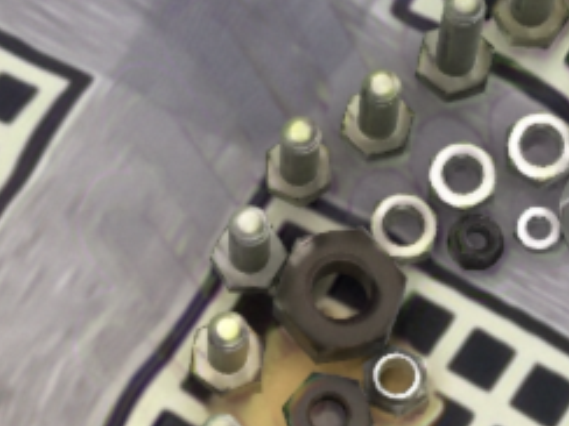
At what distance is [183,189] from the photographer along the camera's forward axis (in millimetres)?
961

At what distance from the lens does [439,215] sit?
3.146 feet

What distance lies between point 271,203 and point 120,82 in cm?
5.4

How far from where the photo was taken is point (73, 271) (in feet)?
3.136

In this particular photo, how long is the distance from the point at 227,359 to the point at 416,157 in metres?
0.087

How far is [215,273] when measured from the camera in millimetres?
955

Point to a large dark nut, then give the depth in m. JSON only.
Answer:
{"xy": [369, 264], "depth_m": 0.934}

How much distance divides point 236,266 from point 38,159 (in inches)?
2.58

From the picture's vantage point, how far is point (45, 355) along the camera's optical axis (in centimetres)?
95.0

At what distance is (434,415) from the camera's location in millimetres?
947

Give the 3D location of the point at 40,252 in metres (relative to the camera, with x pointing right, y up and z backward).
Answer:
(-0.066, -0.011, -0.957)

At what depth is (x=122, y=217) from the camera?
95.9cm

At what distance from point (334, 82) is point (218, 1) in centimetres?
4.0

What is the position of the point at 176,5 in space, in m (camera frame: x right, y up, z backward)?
(-0.030, 0.058, -0.975)

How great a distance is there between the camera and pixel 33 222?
959mm
